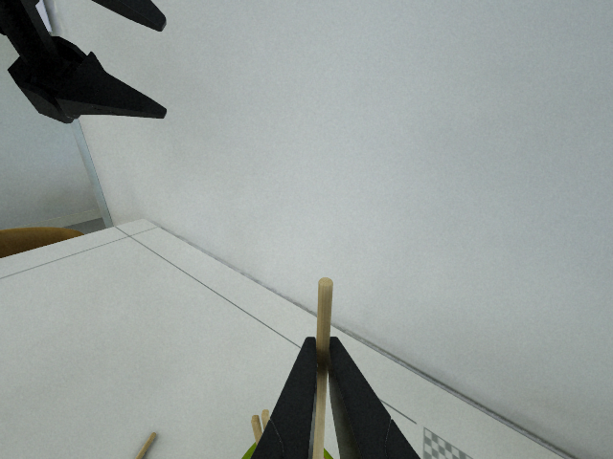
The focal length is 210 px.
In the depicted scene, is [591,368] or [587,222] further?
[591,368]

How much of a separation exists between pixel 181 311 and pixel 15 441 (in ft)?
0.77

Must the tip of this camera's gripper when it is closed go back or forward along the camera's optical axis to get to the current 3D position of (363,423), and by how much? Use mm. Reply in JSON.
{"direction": "back", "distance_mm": 36}

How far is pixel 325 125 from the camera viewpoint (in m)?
0.34

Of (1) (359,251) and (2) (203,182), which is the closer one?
(1) (359,251)

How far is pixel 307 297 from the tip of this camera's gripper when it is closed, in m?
0.44

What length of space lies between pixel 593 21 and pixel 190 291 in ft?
2.37

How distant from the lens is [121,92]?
0.630ft

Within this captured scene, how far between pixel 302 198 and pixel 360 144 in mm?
146

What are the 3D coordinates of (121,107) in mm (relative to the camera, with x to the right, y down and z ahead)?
(-169, -112, 189)

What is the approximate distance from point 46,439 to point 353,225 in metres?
0.52

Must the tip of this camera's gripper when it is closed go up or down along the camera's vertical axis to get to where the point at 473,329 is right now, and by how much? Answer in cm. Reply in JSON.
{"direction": "down", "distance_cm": 11.9}

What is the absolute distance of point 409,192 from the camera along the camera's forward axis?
318 millimetres

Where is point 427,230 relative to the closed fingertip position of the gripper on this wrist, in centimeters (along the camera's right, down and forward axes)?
(18.6, -4.7, 23.9)

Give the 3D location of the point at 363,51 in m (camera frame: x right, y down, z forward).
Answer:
(0.078, -0.243, 0.281)

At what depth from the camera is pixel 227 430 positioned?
0.30 metres

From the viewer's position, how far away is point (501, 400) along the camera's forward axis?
0.37 m

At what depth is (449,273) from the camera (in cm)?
33.4

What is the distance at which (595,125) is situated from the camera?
0.703ft

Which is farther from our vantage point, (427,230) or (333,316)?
(333,316)

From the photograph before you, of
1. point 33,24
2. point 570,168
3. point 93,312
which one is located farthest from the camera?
point 93,312

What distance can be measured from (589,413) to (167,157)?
97.5 centimetres

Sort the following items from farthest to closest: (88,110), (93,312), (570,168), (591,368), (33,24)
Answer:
(93,312) > (591,368) > (570,168) > (88,110) > (33,24)

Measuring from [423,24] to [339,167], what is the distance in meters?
0.19

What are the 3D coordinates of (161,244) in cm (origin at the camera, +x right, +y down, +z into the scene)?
(-44.7, 4.6, 63.7)

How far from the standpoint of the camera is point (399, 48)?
0.26 meters

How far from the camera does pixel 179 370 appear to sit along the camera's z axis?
360 mm
